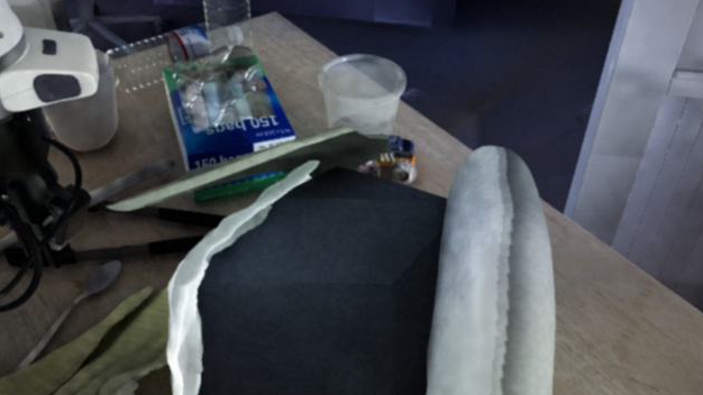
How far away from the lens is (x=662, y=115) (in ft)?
3.811

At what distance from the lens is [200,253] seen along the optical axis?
1.366 ft

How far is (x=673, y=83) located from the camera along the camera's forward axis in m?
1.112

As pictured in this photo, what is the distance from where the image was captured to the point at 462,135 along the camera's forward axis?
2.484 m

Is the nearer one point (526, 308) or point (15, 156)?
point (526, 308)

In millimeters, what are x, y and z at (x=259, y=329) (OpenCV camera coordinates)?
(-66, 95, 496)

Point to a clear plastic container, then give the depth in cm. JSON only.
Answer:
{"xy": [349, 89], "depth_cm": 86.5}

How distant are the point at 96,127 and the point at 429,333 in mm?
540

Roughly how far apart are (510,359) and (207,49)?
0.788 metres

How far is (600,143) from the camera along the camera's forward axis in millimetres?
1209

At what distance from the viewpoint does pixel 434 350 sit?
0.427 metres

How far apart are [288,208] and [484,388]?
8.27 inches

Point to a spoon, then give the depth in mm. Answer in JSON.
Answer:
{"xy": [101, 276], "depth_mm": 733}

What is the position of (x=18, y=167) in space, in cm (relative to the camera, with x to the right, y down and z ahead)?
(-26.0, -2.3, 54.3)

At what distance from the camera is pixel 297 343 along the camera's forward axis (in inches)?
19.88

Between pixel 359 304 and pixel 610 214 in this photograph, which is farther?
pixel 610 214

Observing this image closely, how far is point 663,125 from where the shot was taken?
1.175m

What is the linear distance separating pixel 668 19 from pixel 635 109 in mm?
170
